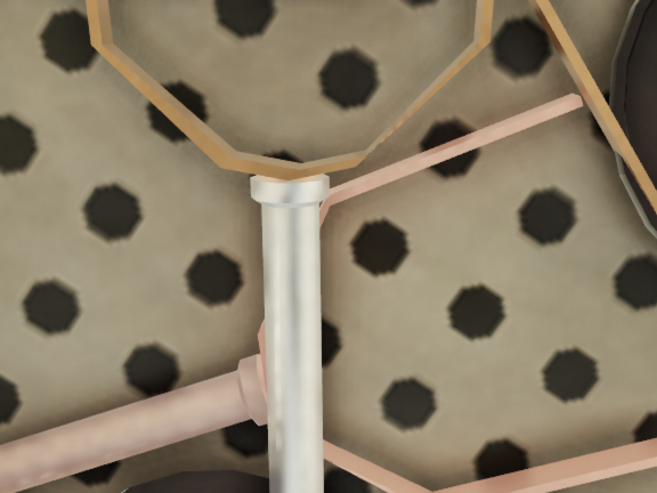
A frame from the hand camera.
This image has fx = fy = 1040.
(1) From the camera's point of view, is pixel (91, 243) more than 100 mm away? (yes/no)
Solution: yes
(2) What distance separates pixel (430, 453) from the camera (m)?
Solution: 0.182 m
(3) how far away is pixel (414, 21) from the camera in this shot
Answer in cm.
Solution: 16.5 cm
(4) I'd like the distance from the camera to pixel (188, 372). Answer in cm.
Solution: 17.9 cm
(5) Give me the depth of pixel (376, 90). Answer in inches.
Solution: 6.6 in
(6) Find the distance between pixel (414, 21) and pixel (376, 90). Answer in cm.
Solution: 1.3 cm
